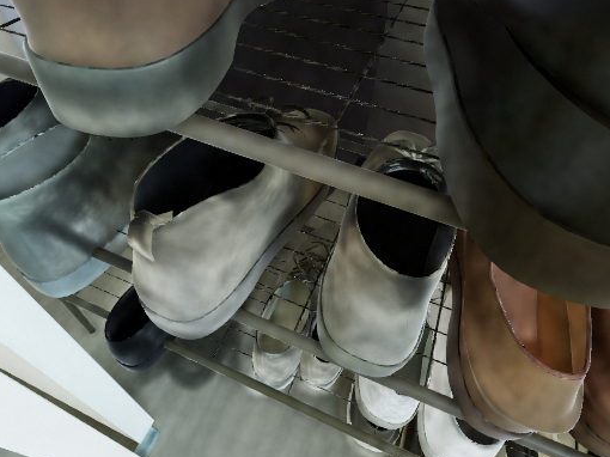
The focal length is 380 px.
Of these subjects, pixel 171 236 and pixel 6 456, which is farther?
pixel 6 456

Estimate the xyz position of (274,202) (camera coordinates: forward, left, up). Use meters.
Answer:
(0.295, 0.024, 0.020)

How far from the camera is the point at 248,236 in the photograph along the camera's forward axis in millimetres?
291

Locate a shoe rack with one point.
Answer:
[406, 196]

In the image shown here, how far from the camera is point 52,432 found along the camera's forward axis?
0.28 metres

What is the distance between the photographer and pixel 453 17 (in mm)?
206

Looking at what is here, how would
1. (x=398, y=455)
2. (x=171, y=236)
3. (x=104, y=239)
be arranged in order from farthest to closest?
1. (x=398, y=455)
2. (x=104, y=239)
3. (x=171, y=236)

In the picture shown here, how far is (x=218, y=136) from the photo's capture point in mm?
181

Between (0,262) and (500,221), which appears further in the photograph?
(0,262)

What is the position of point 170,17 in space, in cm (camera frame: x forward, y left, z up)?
(15.3, 5.5, 8.7)

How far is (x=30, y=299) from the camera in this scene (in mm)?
268

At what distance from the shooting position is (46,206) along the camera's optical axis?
31.9cm

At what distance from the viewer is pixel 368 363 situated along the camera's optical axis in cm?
29.3

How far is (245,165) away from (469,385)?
0.28m

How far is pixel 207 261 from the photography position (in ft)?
0.89

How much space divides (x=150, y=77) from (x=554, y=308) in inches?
13.67

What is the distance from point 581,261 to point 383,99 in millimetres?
646

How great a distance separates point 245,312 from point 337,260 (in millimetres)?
109
